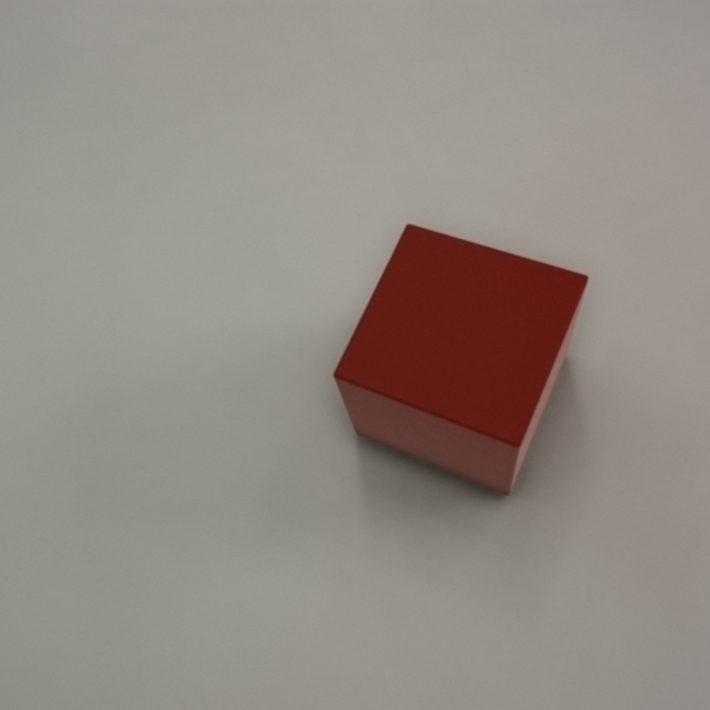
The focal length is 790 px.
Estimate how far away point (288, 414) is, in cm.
24.6
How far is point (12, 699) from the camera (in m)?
0.230
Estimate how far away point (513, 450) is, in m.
0.182
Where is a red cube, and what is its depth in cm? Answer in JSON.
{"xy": [455, 402], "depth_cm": 18.6}
